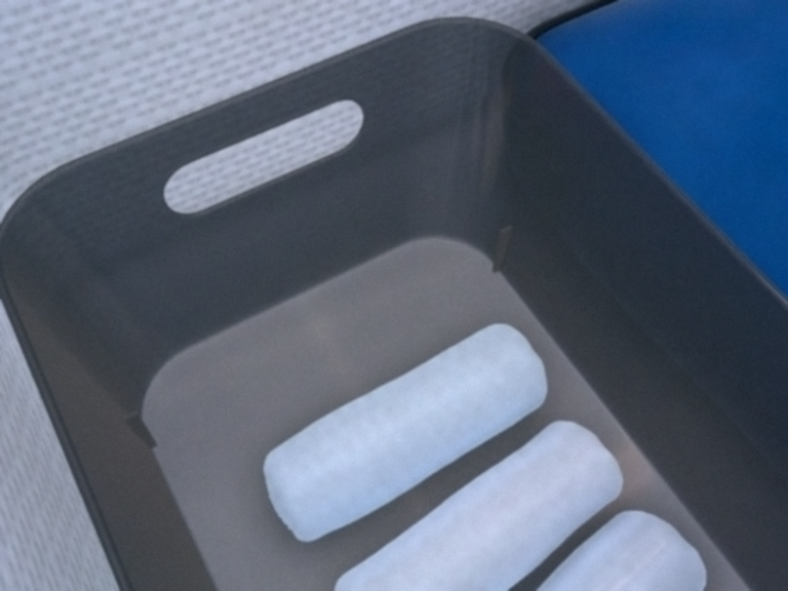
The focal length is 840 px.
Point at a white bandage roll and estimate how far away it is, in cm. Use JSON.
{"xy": [356, 465], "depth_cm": 20.7}
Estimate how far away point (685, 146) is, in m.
0.224
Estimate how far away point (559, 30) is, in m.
0.267
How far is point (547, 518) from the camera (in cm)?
20.2
